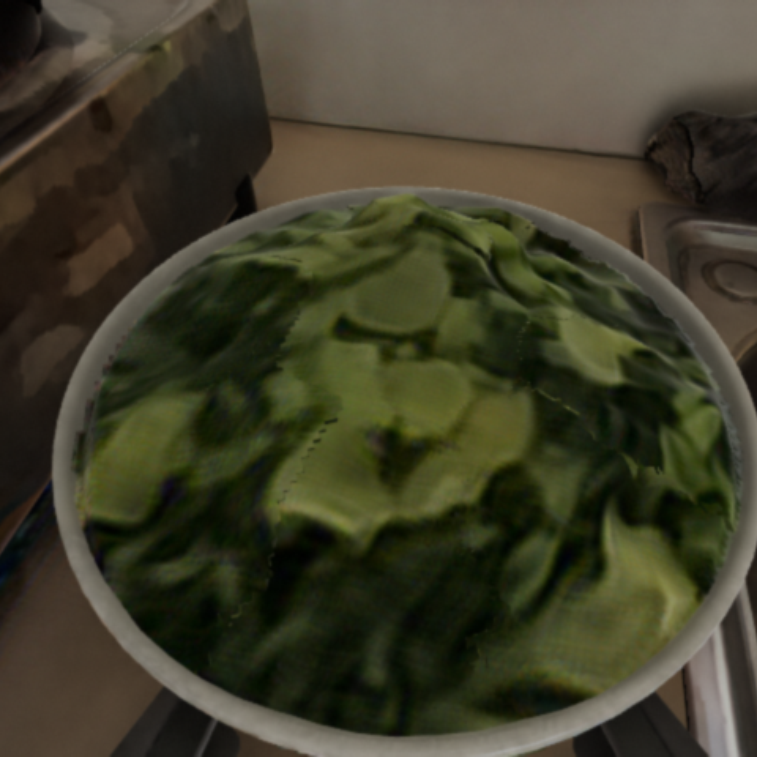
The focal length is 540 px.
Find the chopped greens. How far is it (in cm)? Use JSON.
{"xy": [355, 327], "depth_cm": 10.6}
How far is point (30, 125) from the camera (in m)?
0.142
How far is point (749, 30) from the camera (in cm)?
28.5
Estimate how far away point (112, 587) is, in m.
0.095
